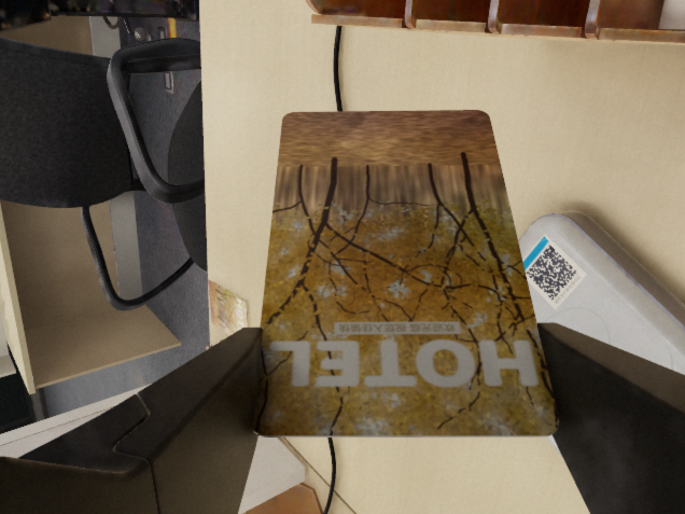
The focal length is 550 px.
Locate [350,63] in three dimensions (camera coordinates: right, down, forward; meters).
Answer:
(0.005, -0.127, 0.359)

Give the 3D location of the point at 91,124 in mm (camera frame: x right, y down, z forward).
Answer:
(-492, -259, 1074)

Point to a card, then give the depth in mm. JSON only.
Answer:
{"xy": [355, 263], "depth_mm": 116}

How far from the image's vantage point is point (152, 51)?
0.988 m

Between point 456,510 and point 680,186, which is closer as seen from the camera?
point 680,186

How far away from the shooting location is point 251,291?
1.757 feet

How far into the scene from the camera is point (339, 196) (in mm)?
127

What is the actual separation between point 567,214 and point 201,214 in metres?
1.092

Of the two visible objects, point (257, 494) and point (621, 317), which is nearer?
point (621, 317)

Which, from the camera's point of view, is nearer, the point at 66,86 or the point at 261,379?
the point at 261,379

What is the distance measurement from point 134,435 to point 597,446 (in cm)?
6.8

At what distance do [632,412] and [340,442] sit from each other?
0.409 m

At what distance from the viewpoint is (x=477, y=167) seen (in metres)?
0.131

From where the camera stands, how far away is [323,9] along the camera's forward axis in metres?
0.175

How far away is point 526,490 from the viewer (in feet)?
1.026

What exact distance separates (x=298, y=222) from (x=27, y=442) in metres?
0.524

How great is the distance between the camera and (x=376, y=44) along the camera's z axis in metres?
0.337

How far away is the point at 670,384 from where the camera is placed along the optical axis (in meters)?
0.076
